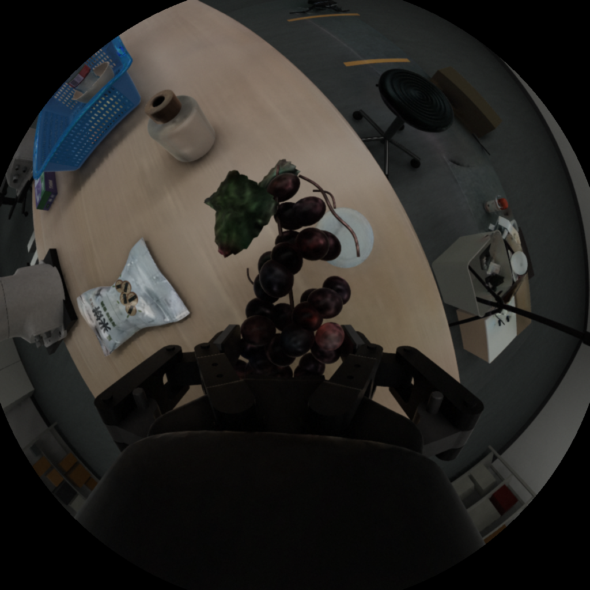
- viewer distance to the stool located at (430, 111) (millimeters): 463
- the frosted bottle located at (186, 133) distance to camera (millimeters): 181
- the white snack bag located at (138, 282)–pixel (167, 374) distance (millimeters): 230
- the white snack bag located at (138, 282) depth estimate (millimeters): 251
- pixel (126, 129) camera depth (millimeters): 225
